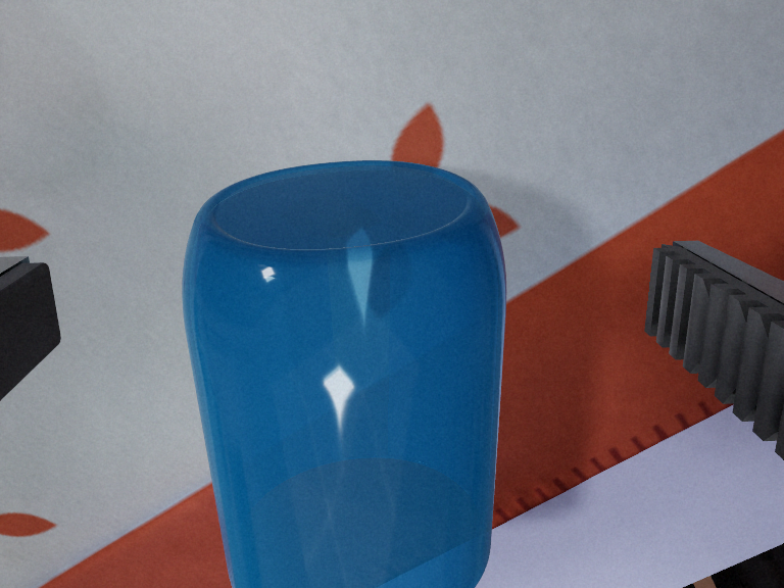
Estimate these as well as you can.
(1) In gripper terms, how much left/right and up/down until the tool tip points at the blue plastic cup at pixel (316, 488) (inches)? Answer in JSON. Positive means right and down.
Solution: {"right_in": -0.4, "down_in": 2.0}
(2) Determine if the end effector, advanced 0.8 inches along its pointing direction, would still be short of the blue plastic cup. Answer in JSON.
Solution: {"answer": true}
